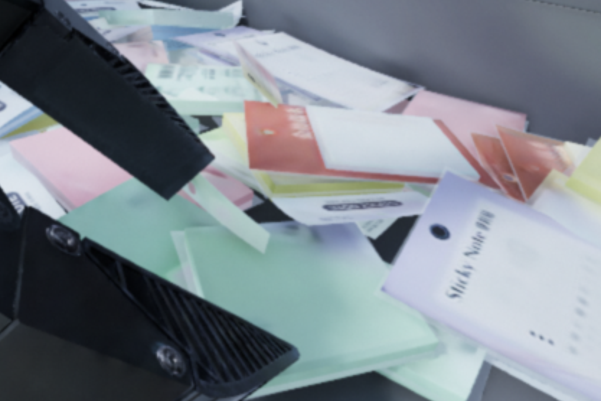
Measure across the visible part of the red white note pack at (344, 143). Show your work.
Physical size ≈ 12.6 cm
Edges: (245, 135), (472, 154)
Size in the image = √((472 − 245)² + (154 − 135)²) = 228 px
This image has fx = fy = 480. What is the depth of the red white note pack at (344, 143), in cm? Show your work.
Depth = focal length × physical size / size in the image = 480 × 12.6 / 228 = 26.5 cm
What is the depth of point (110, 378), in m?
0.07
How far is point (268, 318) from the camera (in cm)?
16.7
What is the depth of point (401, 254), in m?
0.19
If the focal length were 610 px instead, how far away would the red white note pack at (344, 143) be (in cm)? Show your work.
Depth = focal length × physical size / size in the image = 610 × 12.6 / 228 = 33.7 cm
